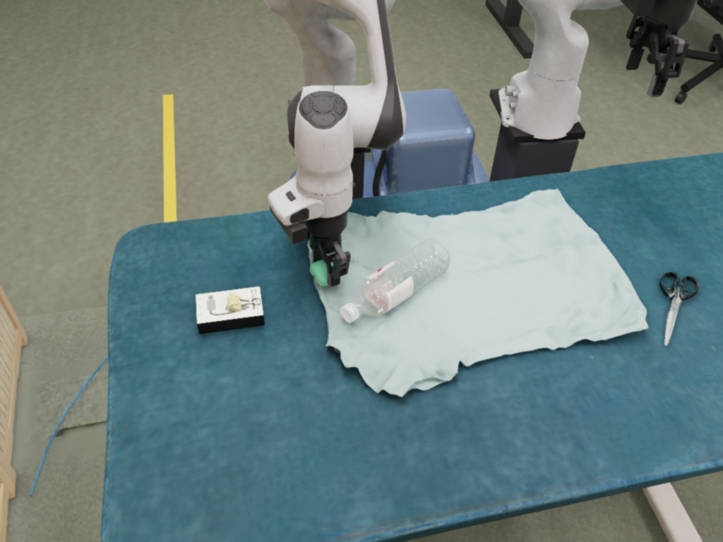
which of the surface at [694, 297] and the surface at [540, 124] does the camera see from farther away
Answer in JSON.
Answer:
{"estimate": "surface at [540, 124]"}
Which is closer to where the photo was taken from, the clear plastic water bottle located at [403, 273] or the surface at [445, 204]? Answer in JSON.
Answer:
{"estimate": "clear plastic water bottle located at [403, 273]"}
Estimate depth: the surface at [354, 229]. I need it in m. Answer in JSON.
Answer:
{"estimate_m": 1.34}
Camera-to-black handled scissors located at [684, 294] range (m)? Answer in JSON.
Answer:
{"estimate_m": 1.23}
